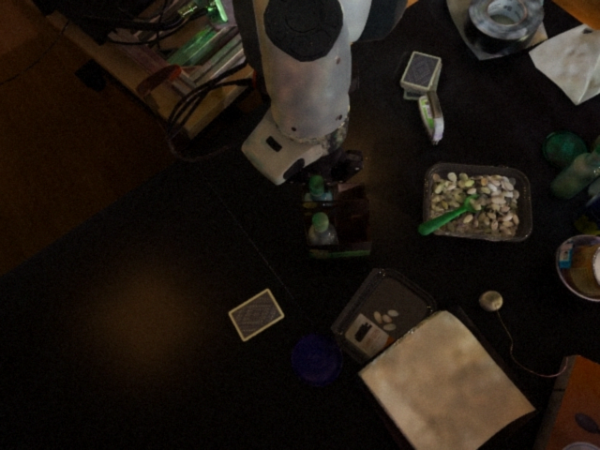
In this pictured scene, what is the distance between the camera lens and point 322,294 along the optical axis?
2.709 ft

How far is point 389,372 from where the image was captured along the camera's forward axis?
2.241ft

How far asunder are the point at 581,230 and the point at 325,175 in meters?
0.516

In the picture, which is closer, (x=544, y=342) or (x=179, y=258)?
(x=544, y=342)

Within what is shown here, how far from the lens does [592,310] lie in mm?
772

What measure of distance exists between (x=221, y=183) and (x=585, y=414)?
75.1 centimetres

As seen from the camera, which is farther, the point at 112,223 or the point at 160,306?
the point at 112,223

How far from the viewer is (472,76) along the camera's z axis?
0.961 metres

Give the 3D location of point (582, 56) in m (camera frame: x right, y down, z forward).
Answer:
(0.601, -0.358, 0.941)

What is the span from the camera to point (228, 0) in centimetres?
89.8

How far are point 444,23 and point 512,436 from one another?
0.858 meters

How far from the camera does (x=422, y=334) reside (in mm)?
705

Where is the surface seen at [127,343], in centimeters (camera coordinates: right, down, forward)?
(-32.3, 22.2, 82.8)

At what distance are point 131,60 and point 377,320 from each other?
0.778 meters

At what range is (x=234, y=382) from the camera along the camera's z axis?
2.579 feet

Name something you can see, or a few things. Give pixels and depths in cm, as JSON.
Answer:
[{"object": "tape roll", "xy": [483, 31], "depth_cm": 93.8}, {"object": "green spoon", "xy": [422, 230], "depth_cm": 77.0}, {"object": "loose white tissue", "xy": [558, 58], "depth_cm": 95.0}]

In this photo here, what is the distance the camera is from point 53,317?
0.859 metres

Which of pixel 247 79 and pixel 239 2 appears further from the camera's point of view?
pixel 247 79
